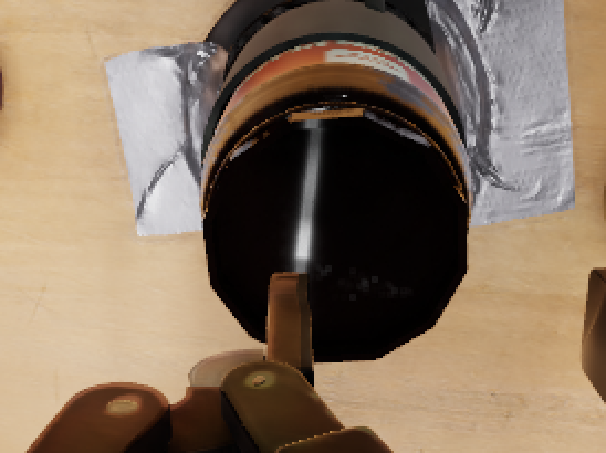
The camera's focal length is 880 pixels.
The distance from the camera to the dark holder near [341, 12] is 27.8 cm.
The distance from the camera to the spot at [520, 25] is 31.2 cm.
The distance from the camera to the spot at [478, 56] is 31.6 cm.
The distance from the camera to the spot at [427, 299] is 21.1 cm.
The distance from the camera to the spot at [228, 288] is 20.7 cm.
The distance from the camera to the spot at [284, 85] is 21.2 cm.
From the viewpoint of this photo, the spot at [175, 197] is 33.8 cm away.
